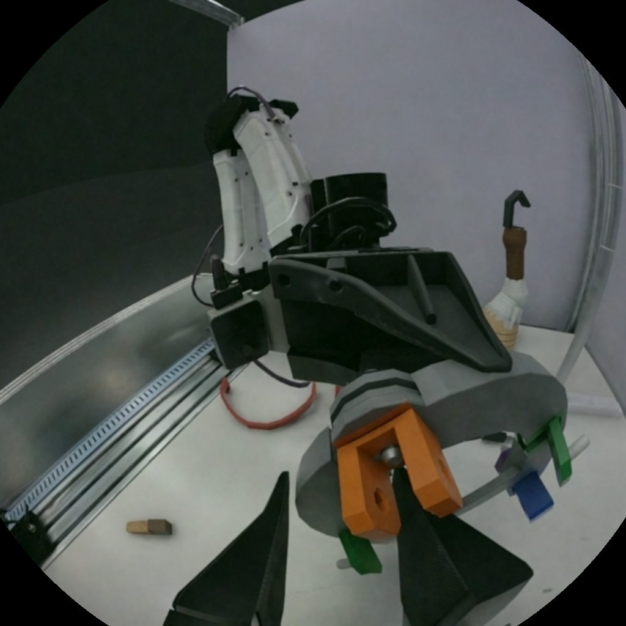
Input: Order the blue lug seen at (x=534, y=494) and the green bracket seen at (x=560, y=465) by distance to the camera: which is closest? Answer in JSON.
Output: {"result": "green bracket"}
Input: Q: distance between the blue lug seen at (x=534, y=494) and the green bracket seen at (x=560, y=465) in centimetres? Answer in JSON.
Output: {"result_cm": 6.1}
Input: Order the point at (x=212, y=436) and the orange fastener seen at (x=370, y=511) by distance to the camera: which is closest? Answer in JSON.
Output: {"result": "orange fastener seen at (x=370, y=511)"}
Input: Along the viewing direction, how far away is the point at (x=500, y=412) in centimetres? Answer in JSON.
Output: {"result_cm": 6.9}
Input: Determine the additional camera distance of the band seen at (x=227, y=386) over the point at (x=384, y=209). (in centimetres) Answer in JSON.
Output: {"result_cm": 19.1}
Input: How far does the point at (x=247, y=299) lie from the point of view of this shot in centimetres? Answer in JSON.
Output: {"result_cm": 17.7}
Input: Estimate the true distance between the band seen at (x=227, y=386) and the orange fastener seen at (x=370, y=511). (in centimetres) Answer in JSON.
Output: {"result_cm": 35.0}
